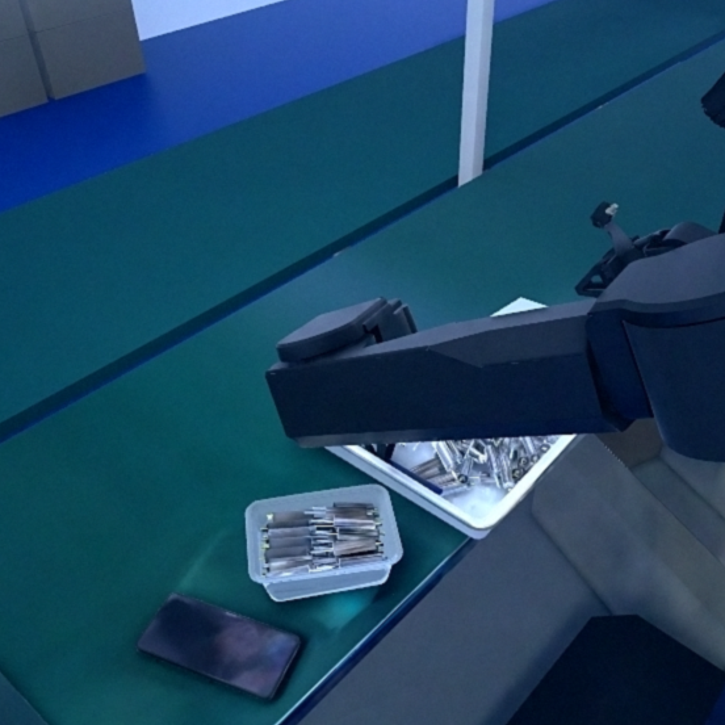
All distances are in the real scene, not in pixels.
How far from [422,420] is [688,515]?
1585 mm

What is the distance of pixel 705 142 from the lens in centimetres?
190.9

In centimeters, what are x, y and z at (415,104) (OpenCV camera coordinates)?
(14.6, -70.5, 213.4)

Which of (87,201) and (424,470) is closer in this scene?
(424,470)

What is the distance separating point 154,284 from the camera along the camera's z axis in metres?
1.488

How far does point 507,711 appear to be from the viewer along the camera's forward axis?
1583mm

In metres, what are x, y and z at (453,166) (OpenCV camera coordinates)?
(0.216, -0.464, 1.839)

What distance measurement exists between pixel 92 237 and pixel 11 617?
35.08 inches

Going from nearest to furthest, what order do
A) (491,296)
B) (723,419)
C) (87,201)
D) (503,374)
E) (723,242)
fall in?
(723,419)
(723,242)
(503,374)
(491,296)
(87,201)

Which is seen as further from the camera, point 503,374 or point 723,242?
point 503,374

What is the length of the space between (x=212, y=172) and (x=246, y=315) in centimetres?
58.5

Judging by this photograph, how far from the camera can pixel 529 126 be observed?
2004mm

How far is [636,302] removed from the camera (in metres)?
0.452

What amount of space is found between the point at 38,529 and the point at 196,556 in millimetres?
219

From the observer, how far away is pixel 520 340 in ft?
1.763

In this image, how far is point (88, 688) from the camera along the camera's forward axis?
87.4cm

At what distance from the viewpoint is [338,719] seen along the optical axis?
1589 mm

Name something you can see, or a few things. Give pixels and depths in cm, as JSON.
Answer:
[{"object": "white bin", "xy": [485, 507], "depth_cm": 103.9}]
